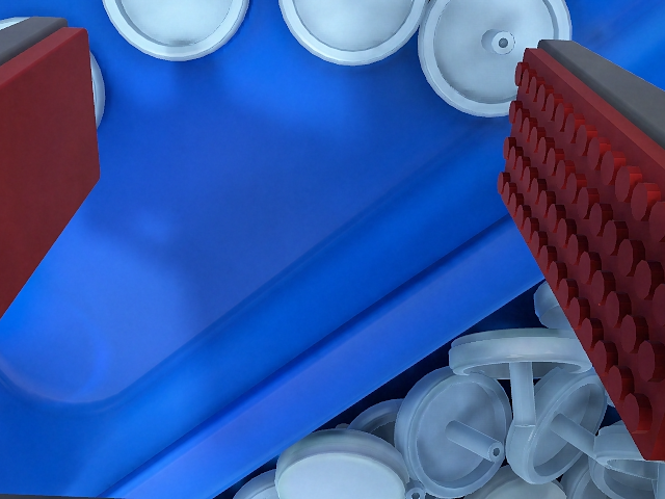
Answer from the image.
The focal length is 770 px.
estimated depth of the point at (x=258, y=57): 6.7 inches.
depth of the point at (x=37, y=171): 3.3 inches.
the point at (x=588, y=440) camera distance: 7.1 inches.
farther from camera (the point at (x=648, y=227) vs the point at (x=185, y=64)): The point at (x=185, y=64).
